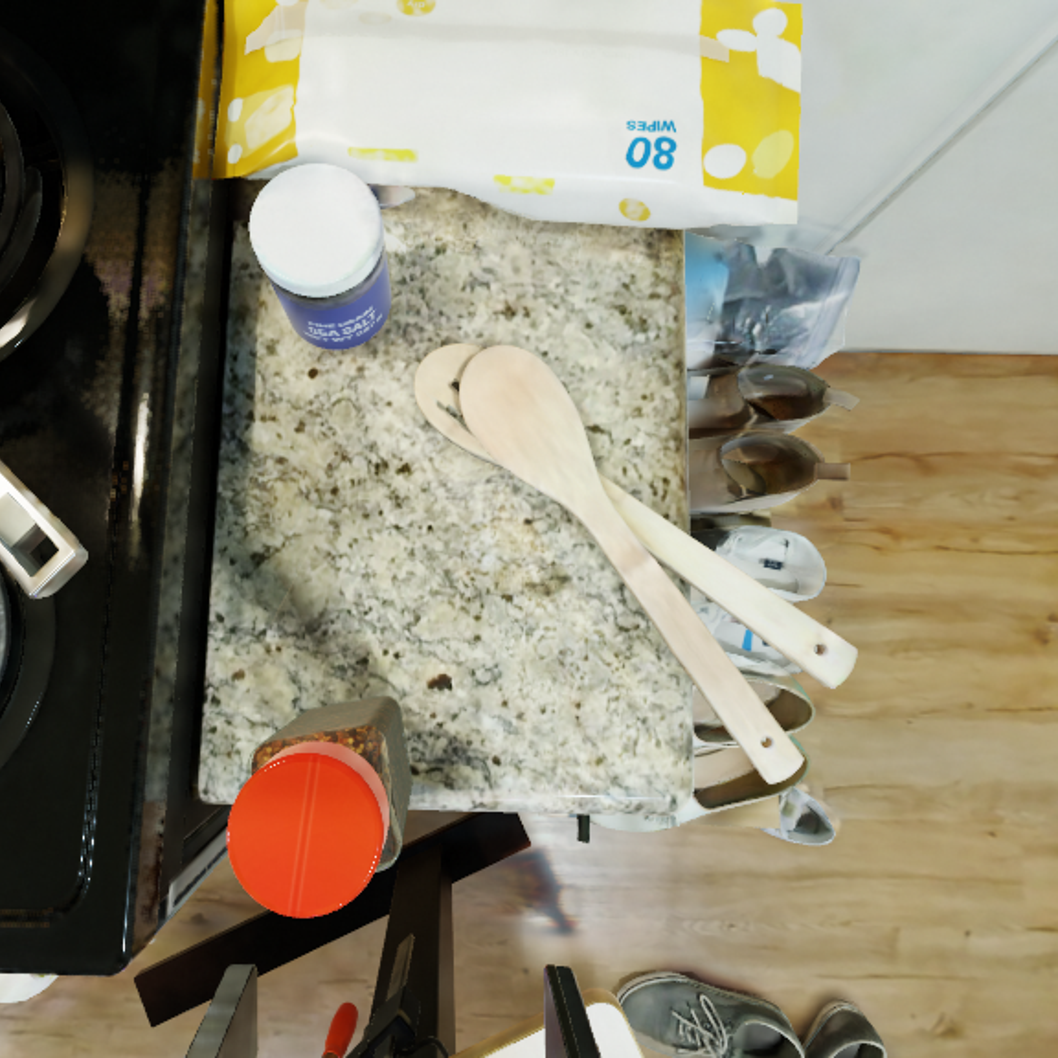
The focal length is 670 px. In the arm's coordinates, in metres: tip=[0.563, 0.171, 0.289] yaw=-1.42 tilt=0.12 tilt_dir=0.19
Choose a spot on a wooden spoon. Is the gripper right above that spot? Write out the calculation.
Wooden spoon: pixel (542, 412)
Where the gripper would land: (427, 768)
Offset right in the picture ≈ 0.066 m
Offset up in the picture ≈ 0.200 m
Picture right, in the arm's axes = (cos(yaw), sin(yaw)) = (cos(-1.42), sin(-1.42)) = (0.150, -0.989)
Picture up, in the arm's axes = (-sin(yaw), cos(yaw)) = (0.989, 0.150)
Move = offset right × picture right + offset up × picture up = 0.066 × (0.150, -0.989) + 0.200 × (0.989, 0.150) = (0.208, -0.035) m
New position = tip + move = (0.563, 0.171) + (0.208, -0.035) = (0.771, 0.136) m
Length of the move = √(0.208² + (-0.035)²) = 0.211 m
Lined up (within 0.02 m)? 0.211 ≥ 0.02, so no
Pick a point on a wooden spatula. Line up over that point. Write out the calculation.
Wooden spatula: pixel (757, 618)
Where the gripper would land: (427, 768)
Offset right in the picture ≈ 0.187 m
Offset up in the picture ≈ 0.084 m
Picture right, in the arm's axes = (cos(yaw), sin(yaw)) = (cos(-1.42), sin(-1.42)) = (0.150, -0.989)
Picture up, in the arm's axes = (-sin(yaw), cos(yaw)) = (0.989, 0.150)
Move = offset right × picture right + offset up × picture up = 0.187 × (0.150, -0.989) + 0.084 × (0.989, 0.150) = (0.111, -0.172) m
New position = tip + move = (0.563, 0.171) + (0.111, -0.172) = (0.674, -0.001) m
Length of the move = √(0.111² + (-0.172)²) = 0.205 m
Lined up already (within 0.02 m)? 0.205 ≥ 0.02, so no
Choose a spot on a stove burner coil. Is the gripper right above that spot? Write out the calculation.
Stove burner coil: pixel (15, 204)
Where the gripper would land: (427, 768)
Offset right in the picture ≈ -0.214 m
Offset up in the picture ≈ 0.297 m
Picture right, in the arm's axes = (cos(yaw), sin(yaw)) = (cos(-1.42), sin(-1.42)) = (0.150, -0.989)
Picture up, in the arm's axes = (-sin(yaw), cos(yaw)) = (0.989, 0.150)
Move = offset right × picture right + offset up × picture up = -0.214 × (0.150, -0.989) + 0.297 × (0.989, 0.150) = (0.262, 0.256) m
New position = tip + move = (0.563, 0.171) + (0.262, 0.256) = (0.825, 0.427) m
Length of the move = √(0.262² + 0.256²) = 0.366 m
Lined up (within 0.02 m)? 0.366 ≥ 0.02, so no
